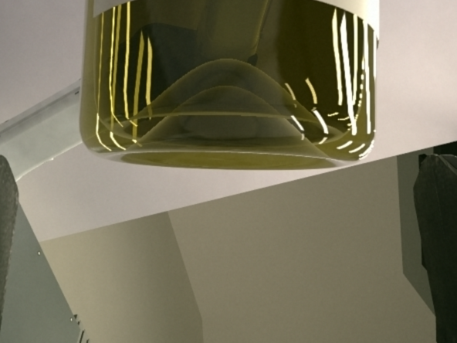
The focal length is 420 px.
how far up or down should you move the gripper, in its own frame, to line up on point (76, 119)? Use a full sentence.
The TCP, moving up or down in gripper coordinates to center on point (76, 119), needs to go 100 millimeters down.
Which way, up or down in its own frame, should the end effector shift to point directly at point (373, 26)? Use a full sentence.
To aim directly at point (373, 26), the end effector must shift, in its own frame, up.
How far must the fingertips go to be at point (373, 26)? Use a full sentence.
Right now, point (373, 26) is 53 millimeters from the gripper tips.
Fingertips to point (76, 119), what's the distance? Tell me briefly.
Straight-line range from the fingertips to point (76, 119): 363 millimeters.
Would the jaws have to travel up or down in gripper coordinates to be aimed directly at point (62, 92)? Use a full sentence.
In the tool frame, pointing straight at point (62, 92) requires the gripper to move down.
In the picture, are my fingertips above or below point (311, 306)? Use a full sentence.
The fingertips appear above point (311, 306) in the picture.
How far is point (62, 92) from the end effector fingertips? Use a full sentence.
Measured from the fingertips, point (62, 92) is 381 millimeters away.
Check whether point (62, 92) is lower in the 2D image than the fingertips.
No.
